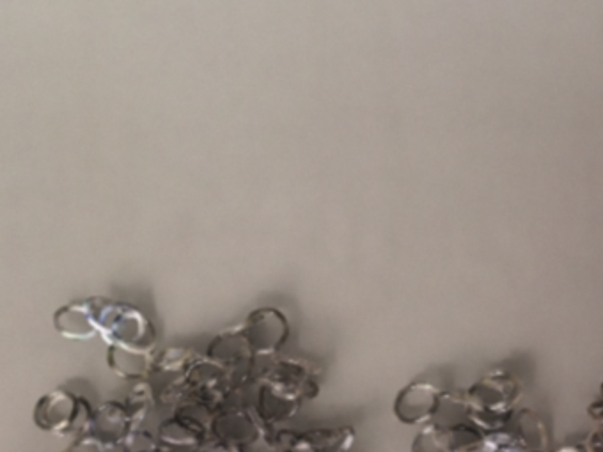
- Give the depth of the surface at column 265, row 100 relative to the camera. Measure in centimeters. Reply in plain English.
- 40.2cm from the camera.
- Work out how far the surface at column 568, row 282 is from the surface at column 265, row 100. Measure in centimeters. Reply in plain English.
- roughly 5.9cm
- Work out how far the surface at column 54, row 245 is from the camera's viewpoint. Measure in centimeters. Reply in plain English.
- The camera is 38.4cm from the surface at column 54, row 245.
- How far off is the surface at column 509, row 15 from whoever took this picture? Measure in centimeters. Reply in plain English.
- 41.4cm from the camera.
- depth from camera for the surface at column 568, row 282
Measure in centimeters. Reply in plain English.
- 38.3cm or so.
- distance the surface at column 43, row 98 and the surface at column 509, row 15
Measure in centimeters. Reply in plain English.
- Close to 8.0cm.
- Please tell me the depth of the surface at column 320, row 259 as seen from the camera. Measure in centimeters. Reply in plain English.
- Approximately 38.4cm.
- Estimate depth: the surface at column 318, row 348. Measure in centimeters. Reply in plain English.
- Roughly 37.5cm from the viewpoint.
